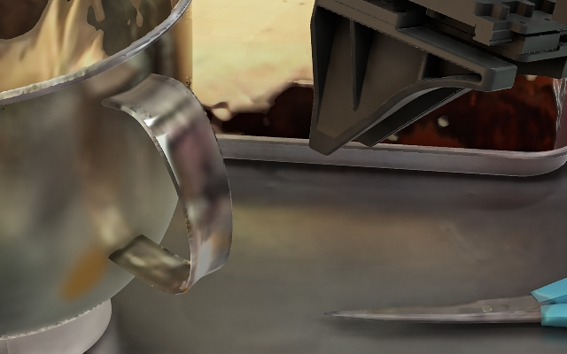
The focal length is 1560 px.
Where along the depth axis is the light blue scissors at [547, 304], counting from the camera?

31.3 inches

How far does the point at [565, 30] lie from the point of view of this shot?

27.4 inches

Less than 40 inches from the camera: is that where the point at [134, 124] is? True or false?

true

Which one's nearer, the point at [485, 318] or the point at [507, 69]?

the point at [507, 69]

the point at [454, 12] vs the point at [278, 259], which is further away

the point at [278, 259]

